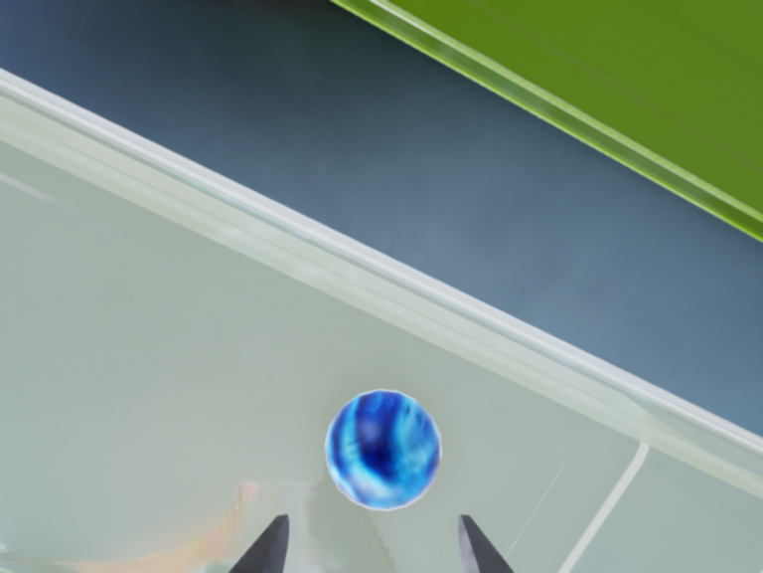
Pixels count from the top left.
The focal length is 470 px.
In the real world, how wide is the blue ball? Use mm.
approx. 27 millimeters

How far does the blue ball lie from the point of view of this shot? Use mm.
approx. 101 millimeters

